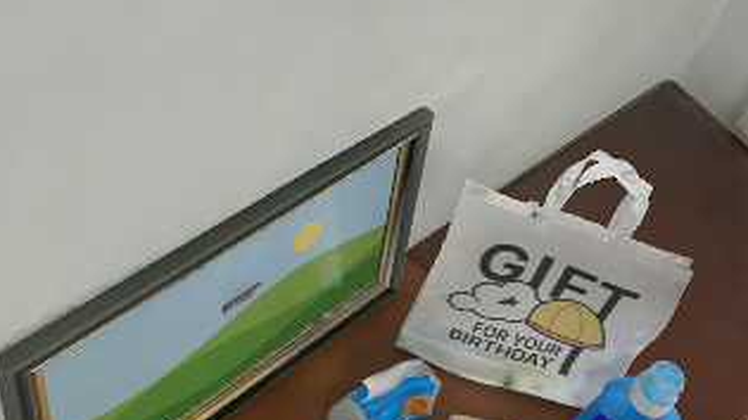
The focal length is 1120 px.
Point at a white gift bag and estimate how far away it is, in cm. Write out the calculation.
Location: (518, 304)
Edges: (448, 227), (666, 324)
Span in pixels = sqrt((666 - 448)**2 + (324 - 227)**2) = 239 px
Actual span ~ 33.1 cm
Depth = focal length * actual span / span in pixels = 1120 * 33.1 / 239 = 155.1 cm
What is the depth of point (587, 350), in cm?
161.7
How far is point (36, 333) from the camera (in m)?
1.112
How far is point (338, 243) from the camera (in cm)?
150.1
